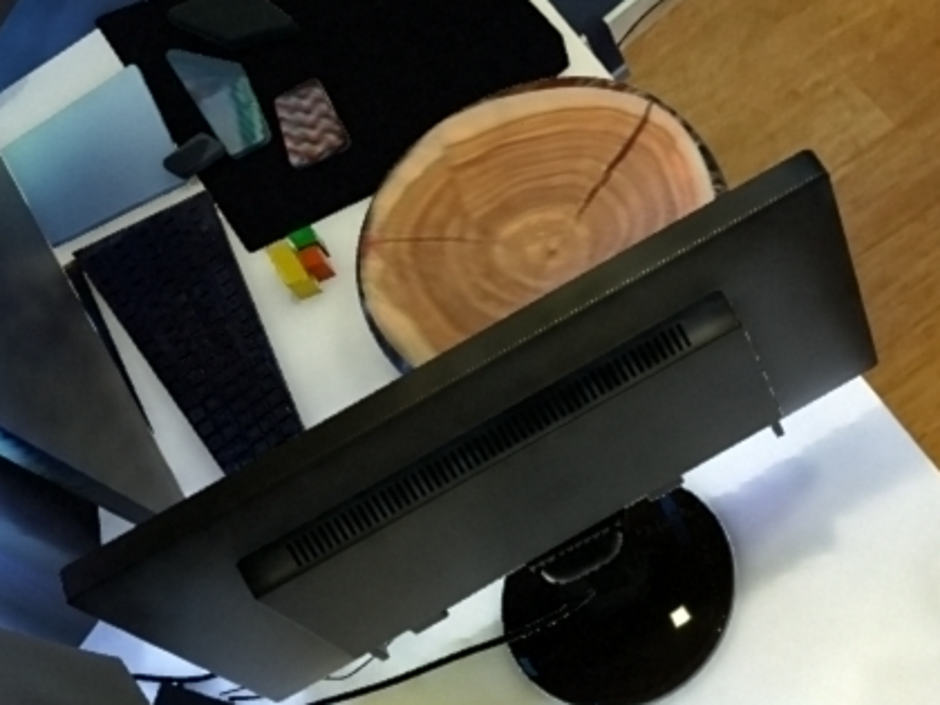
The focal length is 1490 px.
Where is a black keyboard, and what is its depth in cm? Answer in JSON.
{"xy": [249, 401], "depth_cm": 146.9}
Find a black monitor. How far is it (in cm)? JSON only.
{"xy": [238, 558], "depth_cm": 98.7}
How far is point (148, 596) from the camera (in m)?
0.980
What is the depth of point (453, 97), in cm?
161.9
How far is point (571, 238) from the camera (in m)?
1.396
